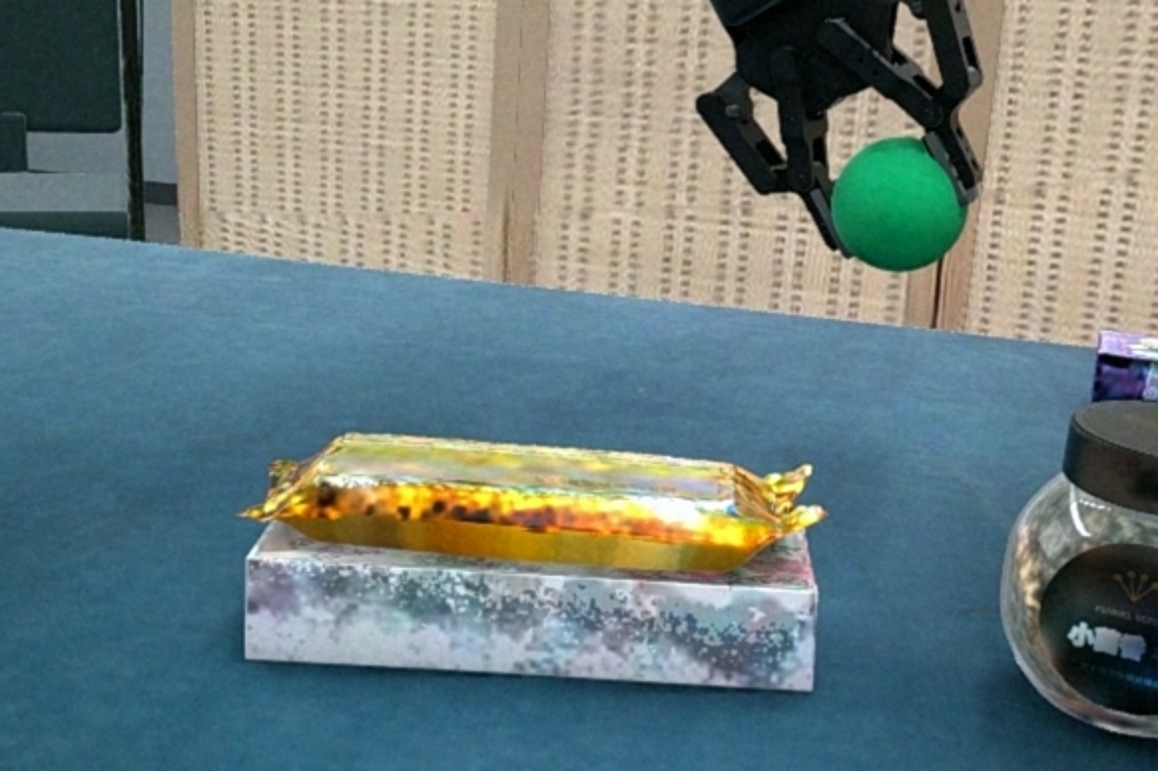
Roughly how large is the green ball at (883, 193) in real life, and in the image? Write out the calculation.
True size ≈ 6.2 cm
Edges: (856, 153), (932, 264)
Apparent size = √((932 − 856)² + (264 − 153)²) = 135 px
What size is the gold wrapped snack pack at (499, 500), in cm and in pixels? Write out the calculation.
True size ≈ 19.6 cm
Edges: (271, 483), (809, 525)
Apparent size = √((809 − 271)² + (525 − 483)²) = 540 px
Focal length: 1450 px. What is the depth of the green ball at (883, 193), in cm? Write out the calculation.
Distance from the camera = focal length × true size ÷ apparent size = 1450 × 6.2 ÷ 135 = 66.6 cm
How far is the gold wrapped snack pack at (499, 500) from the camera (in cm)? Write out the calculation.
Distance from the camera = focal length × true size ÷ apparent size = 1450 × 19.6 ÷ 540 = 52.6 cm
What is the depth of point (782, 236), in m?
1.558
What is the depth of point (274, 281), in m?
1.030
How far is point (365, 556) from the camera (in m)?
0.501
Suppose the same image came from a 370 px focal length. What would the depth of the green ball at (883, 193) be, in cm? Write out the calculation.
Distance from the camera = focal length × true size ÷ apparent size = 370 × 6.2 ÷ 135 = 17.0 cm
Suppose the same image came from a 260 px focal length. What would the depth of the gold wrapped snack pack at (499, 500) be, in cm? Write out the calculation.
Distance from the camera = focal length × true size ÷ apparent size = 260 × 19.6 ÷ 540 = 9.4 cm
